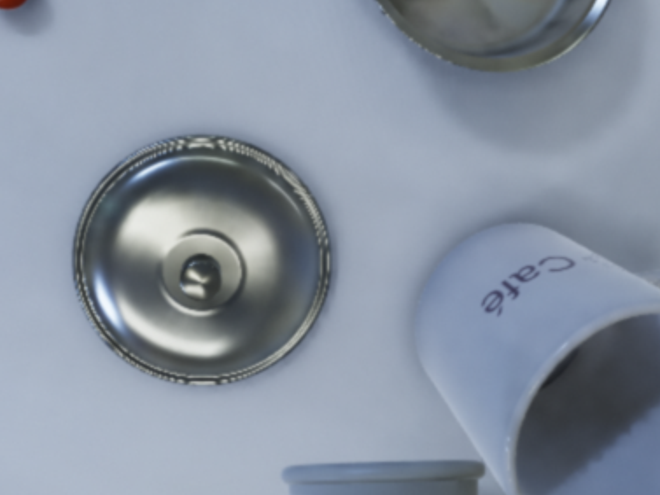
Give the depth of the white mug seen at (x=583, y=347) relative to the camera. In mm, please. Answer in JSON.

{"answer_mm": 282}

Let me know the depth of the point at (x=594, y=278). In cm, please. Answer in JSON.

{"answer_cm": 19.9}

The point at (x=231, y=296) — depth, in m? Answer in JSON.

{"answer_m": 0.249}

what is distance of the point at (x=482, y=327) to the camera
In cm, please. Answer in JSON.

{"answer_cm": 21.4}

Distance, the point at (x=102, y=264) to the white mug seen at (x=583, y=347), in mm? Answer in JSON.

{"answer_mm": 198}

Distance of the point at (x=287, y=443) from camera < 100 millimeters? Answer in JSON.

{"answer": false}

